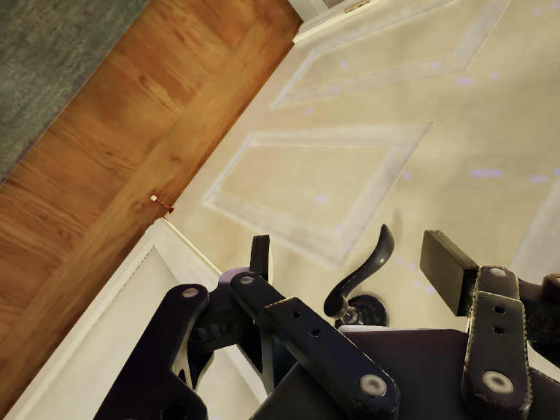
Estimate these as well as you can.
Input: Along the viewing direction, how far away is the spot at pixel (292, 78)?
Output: 104.0 centimetres
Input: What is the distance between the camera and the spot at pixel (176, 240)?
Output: 89.1 centimetres
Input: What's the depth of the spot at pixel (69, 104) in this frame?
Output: 95.2 centimetres
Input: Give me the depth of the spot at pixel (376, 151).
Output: 52.8 centimetres
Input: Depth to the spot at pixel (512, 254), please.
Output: 30.2 centimetres
